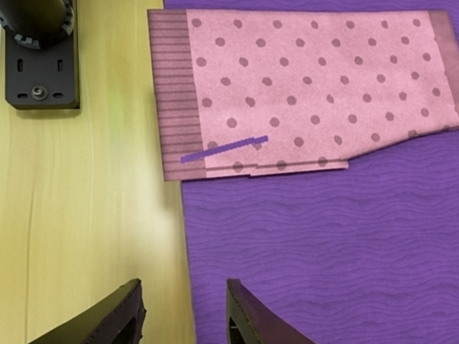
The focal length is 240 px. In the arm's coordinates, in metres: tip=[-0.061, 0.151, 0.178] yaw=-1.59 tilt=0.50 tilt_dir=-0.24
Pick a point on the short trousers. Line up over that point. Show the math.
Short trousers: at (314, 96)
Where the gripper would land: (173, 256)
Gap right in the picture ≈ 0.114 m
Gap up in the picture ≈ 0.140 m
Picture right, in the arm's axes = (cos(yaw), sin(yaw)) = (cos(-1.59), sin(-1.59)) = (-0.019, -1.000)
Picture up, in the arm's axes = (-sin(yaw), cos(yaw)) = (1.000, -0.019)
Move = gap right × picture right + gap up × picture up = 0.114 × (-0.019, -1.000) + 0.140 × (1.000, -0.019) = (0.138, -0.117) m
New position = tip + move = (-0.061, 0.151) + (0.138, -0.117) = (0.077, 0.034) m
Length of the move = √(0.138² + (-0.117)²) = 0.181 m
Lined up to begin with (within 0.02 m)? 0.181 ≥ 0.02, so no
